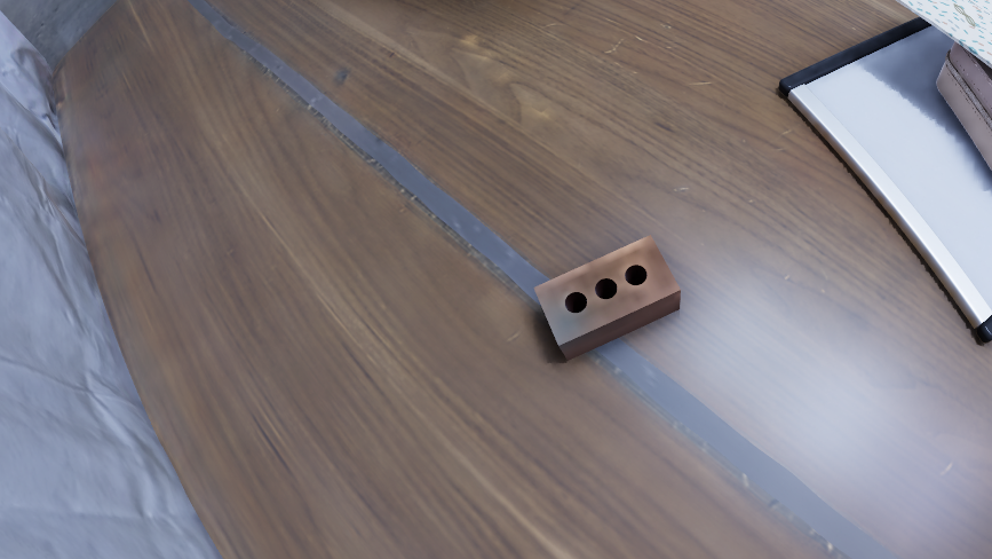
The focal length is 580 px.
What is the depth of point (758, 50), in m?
0.382
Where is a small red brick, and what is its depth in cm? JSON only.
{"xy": [641, 272], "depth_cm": 30.3}
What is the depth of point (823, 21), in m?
0.387
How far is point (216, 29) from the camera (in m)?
0.518
